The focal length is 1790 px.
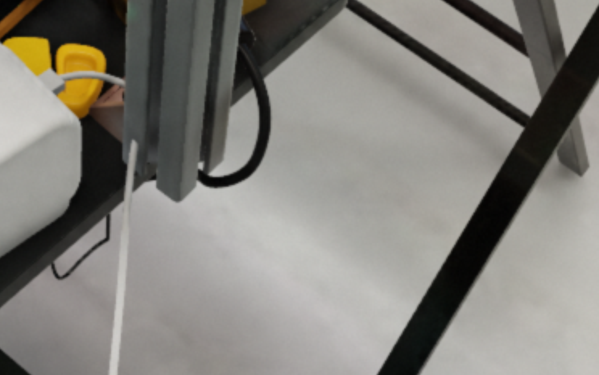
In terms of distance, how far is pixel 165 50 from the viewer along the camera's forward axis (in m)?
0.814

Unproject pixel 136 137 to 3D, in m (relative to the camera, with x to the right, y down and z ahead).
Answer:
(-0.081, -0.025, 0.890)

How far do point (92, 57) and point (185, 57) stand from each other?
0.144m

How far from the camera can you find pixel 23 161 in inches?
32.65

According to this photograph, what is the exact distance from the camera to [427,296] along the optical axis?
4.938ft

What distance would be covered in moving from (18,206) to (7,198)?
0.015 meters

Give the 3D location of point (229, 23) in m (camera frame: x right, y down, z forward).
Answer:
(-0.032, -0.075, 0.818)

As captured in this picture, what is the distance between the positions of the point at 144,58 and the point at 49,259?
12.5 centimetres

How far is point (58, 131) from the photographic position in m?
0.833

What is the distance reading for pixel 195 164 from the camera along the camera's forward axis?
35.25 inches

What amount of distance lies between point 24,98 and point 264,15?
19.0 centimetres

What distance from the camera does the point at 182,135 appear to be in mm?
859

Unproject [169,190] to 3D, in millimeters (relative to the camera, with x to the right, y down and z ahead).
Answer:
(-66, 2, 905)

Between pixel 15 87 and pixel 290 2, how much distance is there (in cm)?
20.5

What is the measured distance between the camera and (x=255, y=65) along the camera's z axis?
36.95 inches

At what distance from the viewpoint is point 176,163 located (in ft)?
2.888

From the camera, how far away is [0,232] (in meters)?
0.862

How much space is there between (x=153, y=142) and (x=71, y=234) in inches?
2.43
